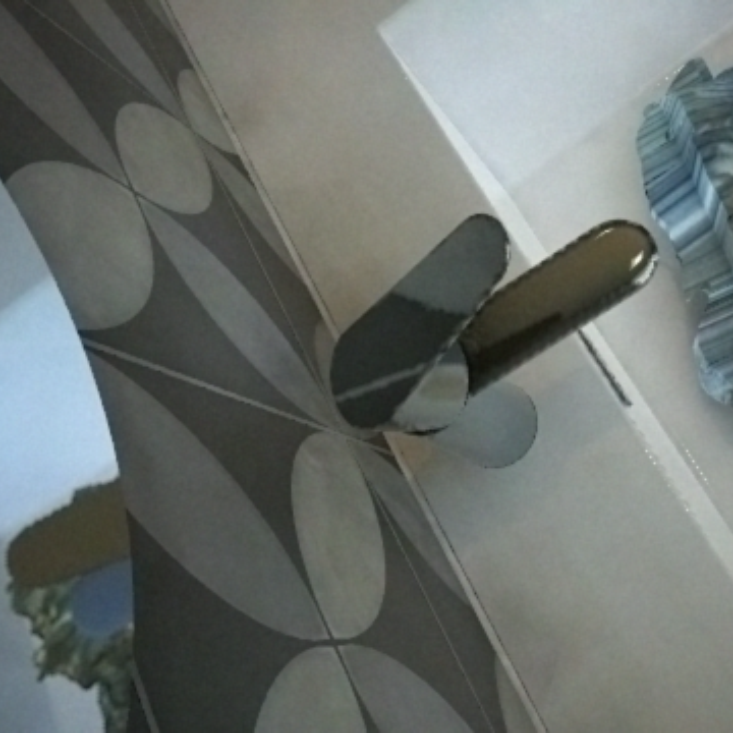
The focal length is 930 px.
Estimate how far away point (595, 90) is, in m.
0.662
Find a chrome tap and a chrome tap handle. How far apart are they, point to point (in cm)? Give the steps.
Chrome tap: at (589, 259), depth ≈ 40.8 cm
Chrome tap handle: at (402, 381), depth ≈ 37.3 cm
Gap in the image plane ≈ 9.7 cm
Depth gap = 40.8 - 37.3 = 3.5 cm
Total distance = √(gap in the image plane² + depth gap²) = √(9.7² + 3.5²) = 10.3 cm
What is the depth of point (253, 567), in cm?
31.8
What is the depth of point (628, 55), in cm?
65.2
